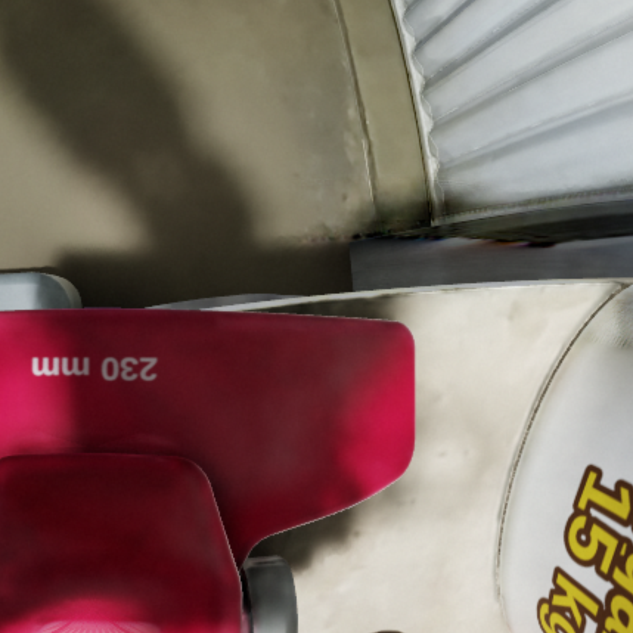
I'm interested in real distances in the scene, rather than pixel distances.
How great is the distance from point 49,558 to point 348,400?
0.109 m

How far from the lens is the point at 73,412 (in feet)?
0.509

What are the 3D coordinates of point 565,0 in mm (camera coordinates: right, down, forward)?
(386, -454, 676)

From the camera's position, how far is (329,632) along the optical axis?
21.8 cm

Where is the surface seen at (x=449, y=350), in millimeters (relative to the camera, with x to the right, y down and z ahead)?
(55, 12, 225)

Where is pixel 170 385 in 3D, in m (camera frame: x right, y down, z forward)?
(-0.045, 0.021, 0.166)

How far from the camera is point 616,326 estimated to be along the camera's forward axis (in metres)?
0.228

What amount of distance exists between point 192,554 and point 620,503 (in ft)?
0.494

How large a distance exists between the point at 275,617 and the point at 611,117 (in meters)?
0.751

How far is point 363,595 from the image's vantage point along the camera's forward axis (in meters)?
0.222

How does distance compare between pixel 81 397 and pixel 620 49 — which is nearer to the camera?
pixel 81 397

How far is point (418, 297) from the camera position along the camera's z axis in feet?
0.721

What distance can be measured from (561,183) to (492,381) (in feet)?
2.281

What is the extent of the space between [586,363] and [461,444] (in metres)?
0.067

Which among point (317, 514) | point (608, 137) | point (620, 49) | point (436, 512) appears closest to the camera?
point (317, 514)

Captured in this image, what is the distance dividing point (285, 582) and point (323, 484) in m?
0.035

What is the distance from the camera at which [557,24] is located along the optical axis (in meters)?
0.721

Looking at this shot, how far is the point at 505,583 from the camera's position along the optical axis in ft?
0.771

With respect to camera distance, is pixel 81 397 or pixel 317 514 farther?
pixel 317 514

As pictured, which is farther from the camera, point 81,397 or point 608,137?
point 608,137

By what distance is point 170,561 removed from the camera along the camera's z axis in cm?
14.8

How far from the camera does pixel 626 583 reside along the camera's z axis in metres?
0.159

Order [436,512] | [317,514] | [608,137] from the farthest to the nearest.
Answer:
1. [608,137]
2. [436,512]
3. [317,514]
